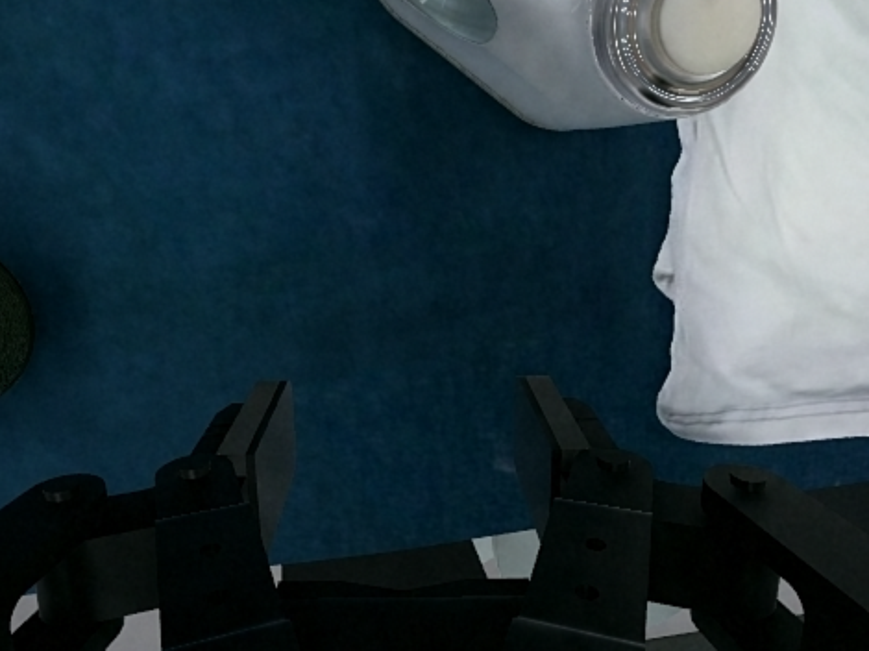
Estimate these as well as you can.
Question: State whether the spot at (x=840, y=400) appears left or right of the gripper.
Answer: right

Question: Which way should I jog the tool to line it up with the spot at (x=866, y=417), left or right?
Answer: right

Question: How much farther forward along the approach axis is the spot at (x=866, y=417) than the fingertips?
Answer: 21.6 centimeters

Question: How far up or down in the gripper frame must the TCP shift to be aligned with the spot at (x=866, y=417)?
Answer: 9.4 centimeters down

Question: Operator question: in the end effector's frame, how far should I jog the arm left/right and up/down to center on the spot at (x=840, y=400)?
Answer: 23.1 centimeters right; 8.4 centimeters down

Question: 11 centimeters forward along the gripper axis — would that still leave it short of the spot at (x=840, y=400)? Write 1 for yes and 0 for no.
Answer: 1

